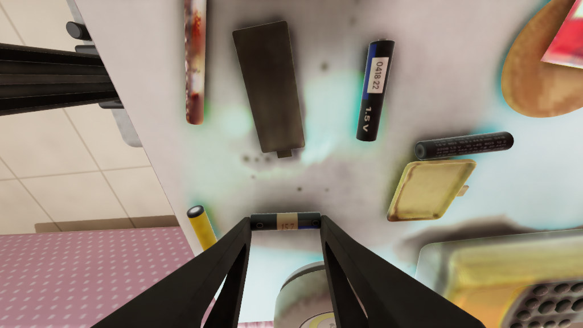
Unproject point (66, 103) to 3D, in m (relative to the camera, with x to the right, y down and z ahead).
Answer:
(-0.441, -0.118, 0.363)

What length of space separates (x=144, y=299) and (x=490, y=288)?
0.168 m

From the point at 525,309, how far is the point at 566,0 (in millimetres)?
164

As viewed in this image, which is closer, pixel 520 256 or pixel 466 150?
pixel 466 150

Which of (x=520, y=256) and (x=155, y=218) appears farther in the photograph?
(x=155, y=218)

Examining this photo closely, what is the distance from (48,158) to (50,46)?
534mm

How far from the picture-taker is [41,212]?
1.049 meters

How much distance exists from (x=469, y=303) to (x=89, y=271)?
1087 mm

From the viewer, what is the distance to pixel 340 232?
3.38 inches

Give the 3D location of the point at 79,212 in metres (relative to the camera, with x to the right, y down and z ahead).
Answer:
(-1.205, 0.277, 1.051)

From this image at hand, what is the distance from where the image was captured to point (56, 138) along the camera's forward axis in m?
0.866

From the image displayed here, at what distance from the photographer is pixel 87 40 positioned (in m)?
0.529

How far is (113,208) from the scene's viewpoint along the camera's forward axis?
104.1cm

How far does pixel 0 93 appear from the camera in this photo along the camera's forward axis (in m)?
0.281

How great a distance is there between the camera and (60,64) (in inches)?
13.89

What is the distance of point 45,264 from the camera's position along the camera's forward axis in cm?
73.8

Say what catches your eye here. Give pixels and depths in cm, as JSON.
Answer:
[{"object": "black battery", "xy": [255, 224], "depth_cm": 11.0}, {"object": "yellow plastic battery cover", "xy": [437, 180], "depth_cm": 10.5}, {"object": "long thin strip", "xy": [197, 57], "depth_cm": 8.0}, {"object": "dark plastic battery cover", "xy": [272, 122], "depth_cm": 9.6}]
